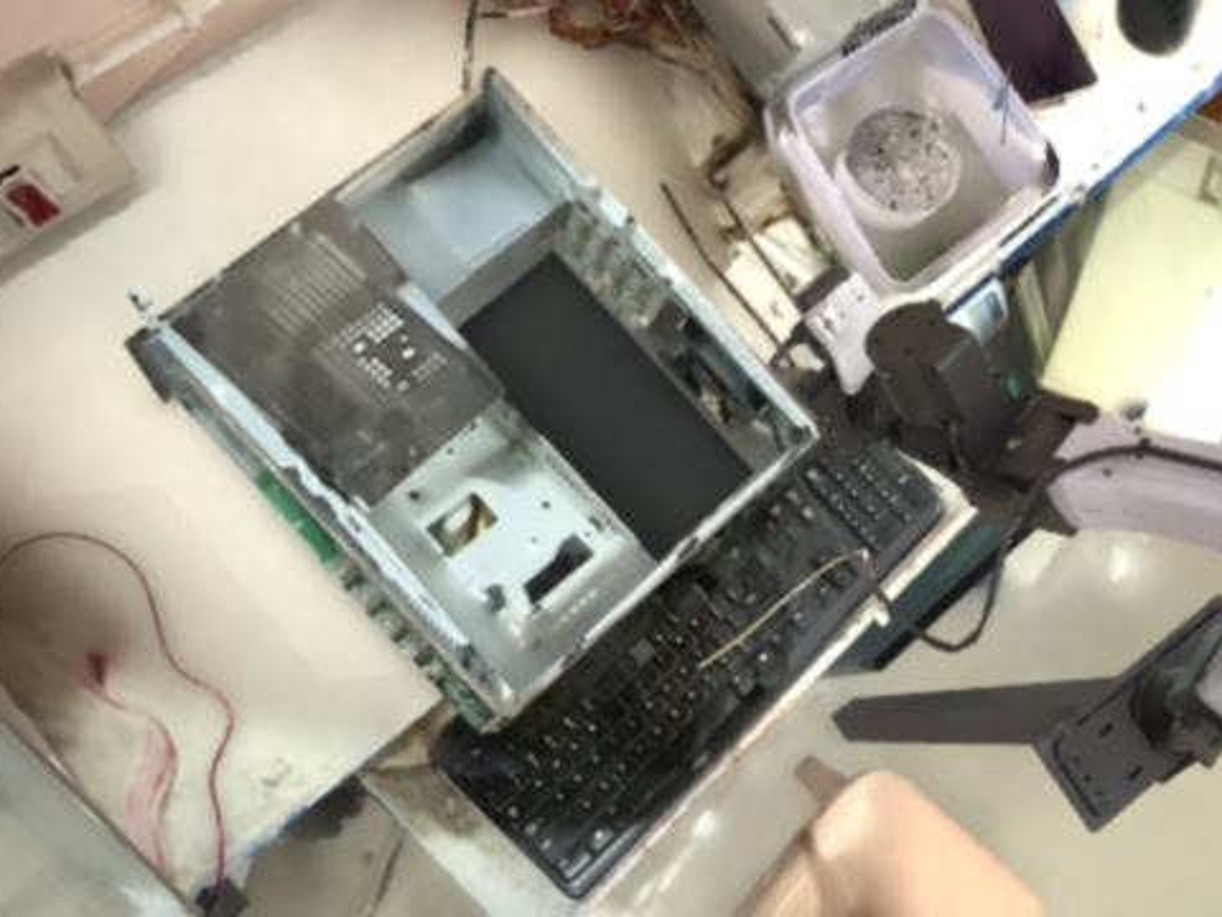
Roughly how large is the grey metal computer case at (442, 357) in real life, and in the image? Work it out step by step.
Physical size ≈ 32.5 cm
Opposite edges: (306, 209), (655, 588)
Apparent size = √((655 - 306)² + (588 - 209)²) = 515 px
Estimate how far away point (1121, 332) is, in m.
1.79
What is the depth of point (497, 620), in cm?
87.4
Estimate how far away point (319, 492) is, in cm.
82.9
